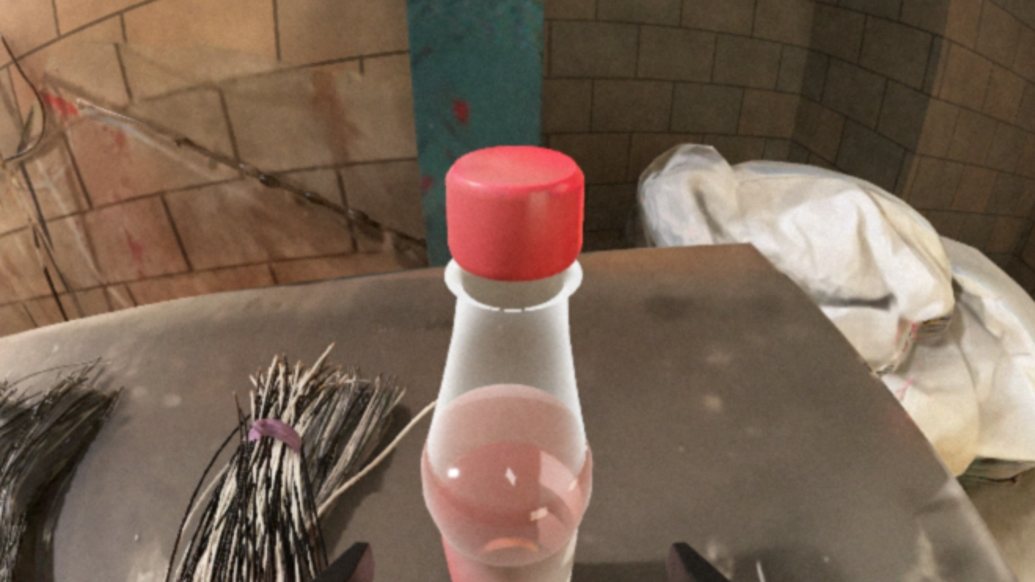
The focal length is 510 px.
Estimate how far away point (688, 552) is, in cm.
12.9
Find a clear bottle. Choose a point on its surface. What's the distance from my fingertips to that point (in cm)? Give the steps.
Where the fingertips would meet: at (520, 560), depth ≈ 13.9 cm
Clear bottle: at (523, 402), depth ≈ 11.3 cm
Ahead = object depth − fingertip depth = 11.3 − 13.9 = -2.6 cm
Right of the fingertips ≈ 0.1 cm
Down from the fingertips ≈ -4.8 cm
Distance = √(ahead² + right² + down²) = √((-2.6)² + 0.1² + (-4.8)²) = 5.5 cm
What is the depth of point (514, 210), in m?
0.084
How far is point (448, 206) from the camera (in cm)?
9.2
